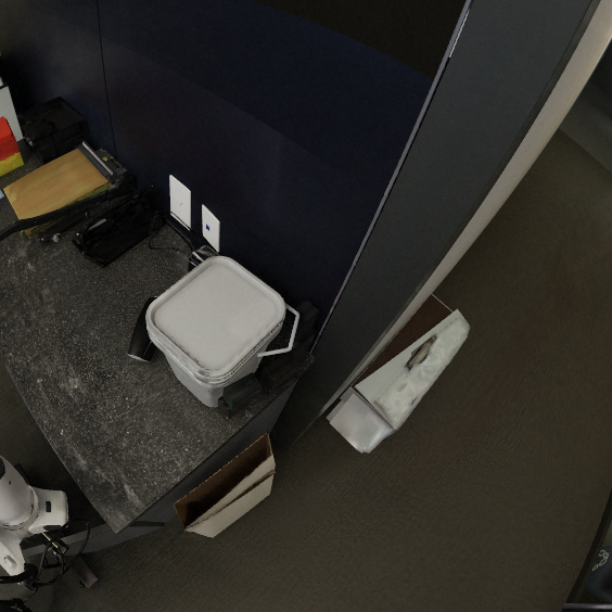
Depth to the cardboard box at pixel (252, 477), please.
About 39.1 in.

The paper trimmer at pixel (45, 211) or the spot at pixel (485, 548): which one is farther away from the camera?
The spot at pixel (485, 548).

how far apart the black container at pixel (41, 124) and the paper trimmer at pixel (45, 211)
About 17.1 in.

